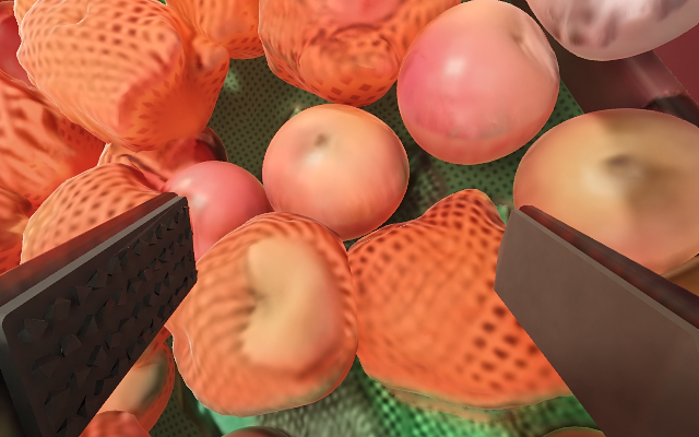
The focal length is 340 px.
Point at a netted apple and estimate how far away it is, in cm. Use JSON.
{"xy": [131, 80], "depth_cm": 16.5}
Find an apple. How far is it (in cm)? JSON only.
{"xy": [368, 162], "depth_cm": 17.2}
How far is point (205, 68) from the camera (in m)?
0.201
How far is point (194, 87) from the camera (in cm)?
20.4
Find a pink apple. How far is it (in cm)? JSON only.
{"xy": [511, 77], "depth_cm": 14.1}
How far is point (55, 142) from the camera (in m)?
0.199
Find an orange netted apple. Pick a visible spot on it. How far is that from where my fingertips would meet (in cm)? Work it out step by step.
Where the fingertips would meet: at (349, 245), depth: about 9.1 cm
Orange netted apple: at (227, 339), depth: about 13.6 cm
Ahead = object depth - fingertip depth = 13.6 - 9.1 = 4.5 cm
Right of the fingertips: about -4.9 cm
Down from the fingertips: about 4.2 cm
Total distance = sqrt(ahead^2 + right^2 + down^2) = sqrt(4.5^2 + (-4.9)^2 + 4.2^2) = 7.9 cm
